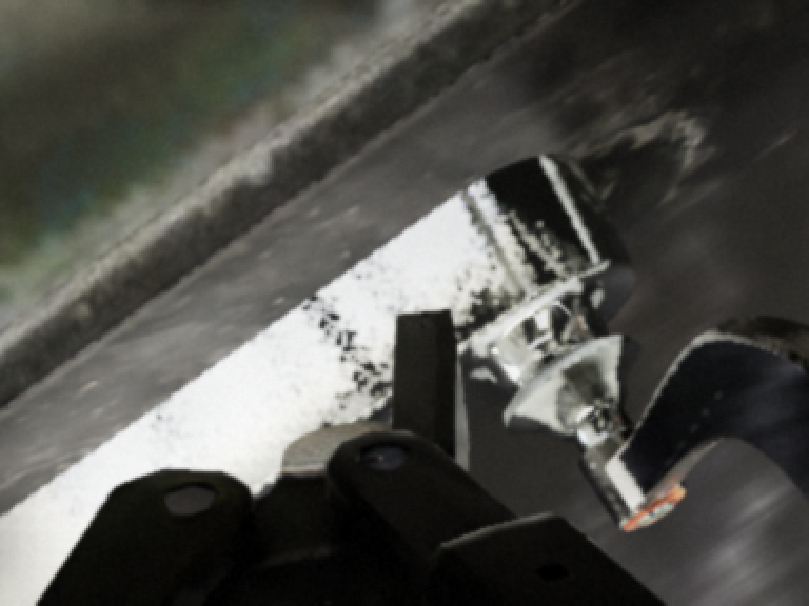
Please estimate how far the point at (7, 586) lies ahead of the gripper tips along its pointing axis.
Still 5 centimetres.
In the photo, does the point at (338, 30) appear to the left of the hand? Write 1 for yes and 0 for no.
1
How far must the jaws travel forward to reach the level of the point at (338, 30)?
The point at (338, 30) is 6 centimetres ahead.
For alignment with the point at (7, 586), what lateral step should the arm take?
For the point at (7, 586): 12 centimetres to the left.
